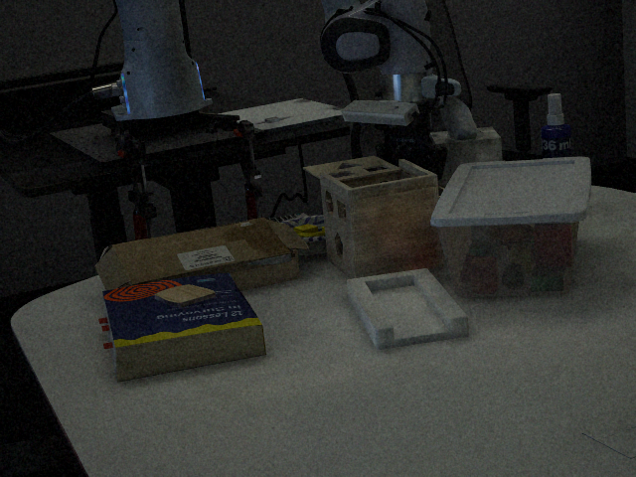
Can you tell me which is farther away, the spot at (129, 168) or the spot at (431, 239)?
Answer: That would be the spot at (129, 168).
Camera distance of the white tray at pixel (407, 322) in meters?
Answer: 1.49m or so.
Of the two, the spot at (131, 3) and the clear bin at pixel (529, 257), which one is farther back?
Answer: The spot at (131, 3) is further away.
